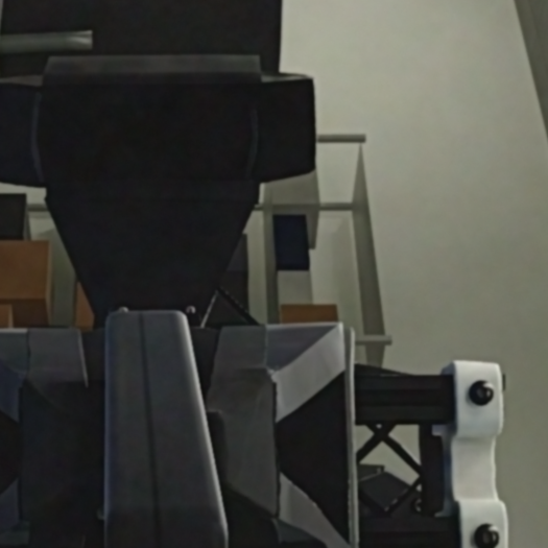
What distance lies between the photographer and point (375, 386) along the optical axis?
1.015ft

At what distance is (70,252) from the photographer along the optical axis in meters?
0.371

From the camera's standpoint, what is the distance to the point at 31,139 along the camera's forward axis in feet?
1.225

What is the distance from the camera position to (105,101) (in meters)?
0.369

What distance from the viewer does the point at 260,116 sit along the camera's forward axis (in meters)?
0.377

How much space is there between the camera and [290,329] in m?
0.294

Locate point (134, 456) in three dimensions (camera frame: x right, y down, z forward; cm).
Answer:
(-1.7, 2.3, 17.9)

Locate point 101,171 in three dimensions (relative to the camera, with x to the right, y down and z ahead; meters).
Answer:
(-0.045, -0.027, 0.377)

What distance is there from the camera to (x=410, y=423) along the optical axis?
0.315 m

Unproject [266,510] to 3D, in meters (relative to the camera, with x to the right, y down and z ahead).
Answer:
(-0.001, 0.040, 0.244)

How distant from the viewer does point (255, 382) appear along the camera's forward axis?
250mm

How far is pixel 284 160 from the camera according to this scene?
0.385m
